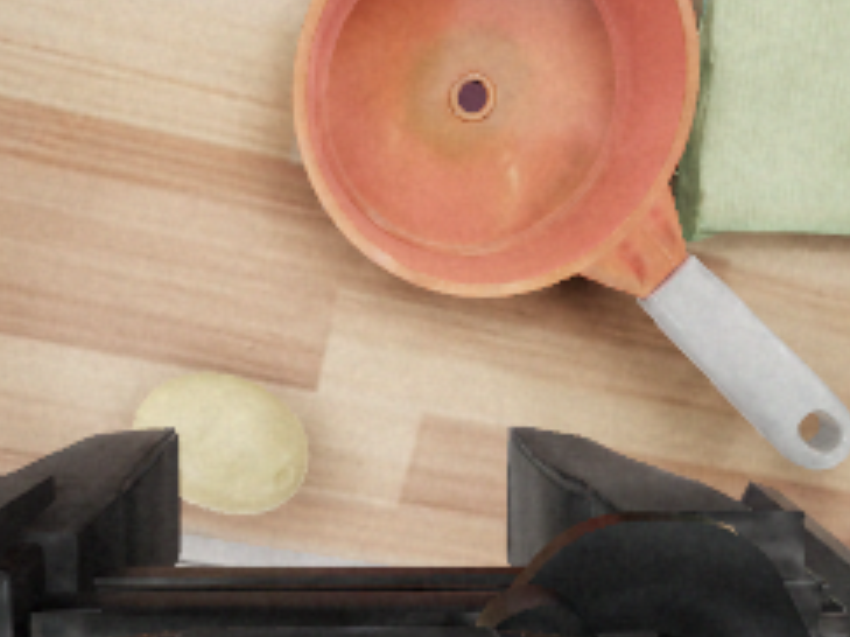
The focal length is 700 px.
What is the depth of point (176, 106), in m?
0.170
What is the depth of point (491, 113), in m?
0.173
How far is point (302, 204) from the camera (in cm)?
17.9
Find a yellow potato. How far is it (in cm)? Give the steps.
Pixel: (232, 442)
Edge pixels: (181, 375), (274, 507)
Size in pixels = √((274 - 181)² + (507 - 375)²) = 161 px
True size ≈ 3.9 cm
Depth = focal length · true size / size in pixels = 700 · 3.9 / 161 = 17.0 cm
